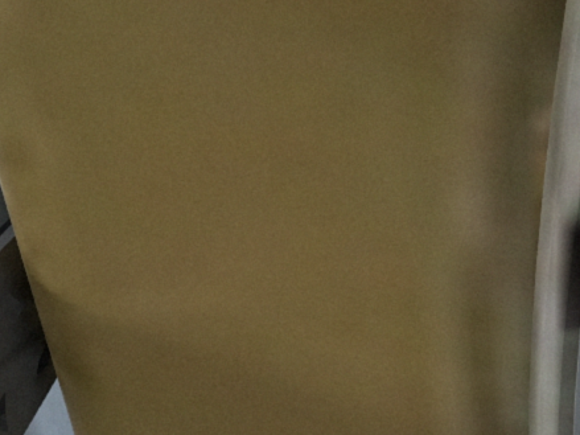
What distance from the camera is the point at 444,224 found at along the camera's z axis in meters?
0.051

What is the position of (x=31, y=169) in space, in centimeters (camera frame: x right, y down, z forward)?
(-1.9, -0.3, 5.2)

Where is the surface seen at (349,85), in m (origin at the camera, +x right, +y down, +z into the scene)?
(0.004, -0.009, 0.047)

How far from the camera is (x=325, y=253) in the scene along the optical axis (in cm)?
5.3

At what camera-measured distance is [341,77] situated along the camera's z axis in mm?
47

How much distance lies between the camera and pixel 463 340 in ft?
0.182

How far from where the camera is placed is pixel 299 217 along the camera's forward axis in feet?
0.170

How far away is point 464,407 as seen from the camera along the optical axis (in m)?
0.059

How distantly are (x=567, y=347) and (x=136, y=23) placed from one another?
0.129 feet

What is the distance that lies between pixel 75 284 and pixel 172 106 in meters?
0.018

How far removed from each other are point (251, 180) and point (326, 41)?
1.2 cm

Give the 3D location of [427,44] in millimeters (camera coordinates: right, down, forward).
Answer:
(9, -12, 45)

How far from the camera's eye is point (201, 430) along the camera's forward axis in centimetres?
6.2

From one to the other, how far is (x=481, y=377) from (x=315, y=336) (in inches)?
0.59

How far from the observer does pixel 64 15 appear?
0.047 metres

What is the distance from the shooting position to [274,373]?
2.31 inches

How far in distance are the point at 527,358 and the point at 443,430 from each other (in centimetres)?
1.1
